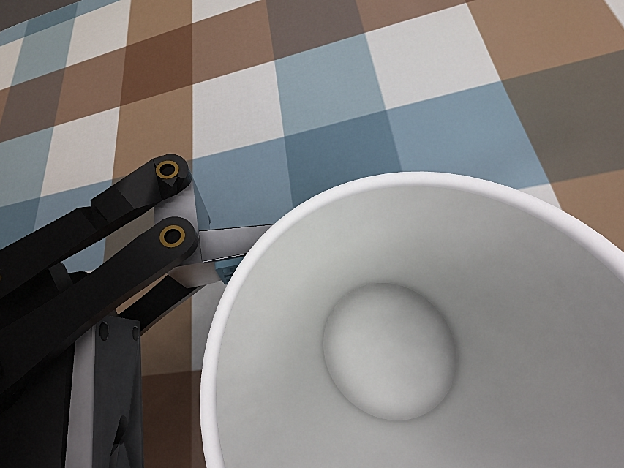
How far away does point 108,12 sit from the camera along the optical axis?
245 millimetres

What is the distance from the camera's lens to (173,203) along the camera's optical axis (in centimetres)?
7.4

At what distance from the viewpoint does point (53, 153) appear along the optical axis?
205 millimetres

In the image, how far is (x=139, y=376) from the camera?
0.254ft

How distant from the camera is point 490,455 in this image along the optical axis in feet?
0.219

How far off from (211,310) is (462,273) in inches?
4.84

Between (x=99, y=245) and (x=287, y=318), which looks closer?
(x=287, y=318)

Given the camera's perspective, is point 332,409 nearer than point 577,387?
No

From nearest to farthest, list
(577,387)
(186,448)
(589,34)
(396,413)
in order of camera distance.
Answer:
(577,387)
(396,413)
(186,448)
(589,34)

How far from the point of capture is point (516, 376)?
7.0 centimetres

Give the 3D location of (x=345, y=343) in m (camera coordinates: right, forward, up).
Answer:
(0.014, 0.114, -0.046)

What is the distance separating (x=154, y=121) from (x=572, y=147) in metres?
0.253

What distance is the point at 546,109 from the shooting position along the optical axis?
0.146 m

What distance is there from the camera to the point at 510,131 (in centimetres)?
14.6

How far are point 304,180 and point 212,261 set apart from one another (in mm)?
98

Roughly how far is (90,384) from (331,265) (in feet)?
0.210

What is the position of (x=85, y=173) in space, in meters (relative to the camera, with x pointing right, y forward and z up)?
(-0.169, 0.192, 0.045)

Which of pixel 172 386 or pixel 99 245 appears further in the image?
pixel 99 245

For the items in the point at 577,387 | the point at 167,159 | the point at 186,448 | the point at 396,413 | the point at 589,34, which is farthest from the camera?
the point at 589,34

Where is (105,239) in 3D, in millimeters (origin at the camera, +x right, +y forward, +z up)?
(-137, 172, -4)

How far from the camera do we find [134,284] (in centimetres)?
6.1

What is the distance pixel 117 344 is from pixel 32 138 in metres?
0.257

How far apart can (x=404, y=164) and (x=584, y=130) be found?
8.5 centimetres
